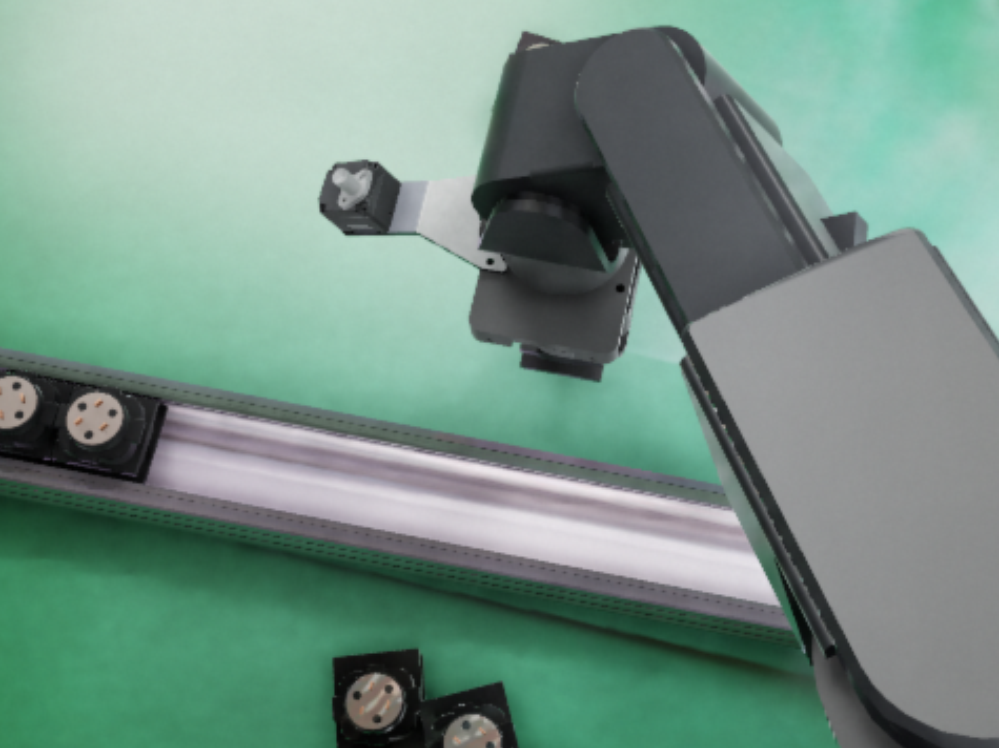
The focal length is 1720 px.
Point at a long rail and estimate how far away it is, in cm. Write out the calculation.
Position in the image: (564, 553)
Edge pixels: (340, 560), (368, 418)
Size in the image = sqrt((368 - 340)^2 + (560 - 418)^2) = 145 px
True size ≈ 7.2 cm
Distance = focal length * true size / size in the image = 1720 * 7.2 / 145 = 85.4 cm
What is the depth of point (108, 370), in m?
0.841
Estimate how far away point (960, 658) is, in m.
0.432
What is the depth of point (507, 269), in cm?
74.2
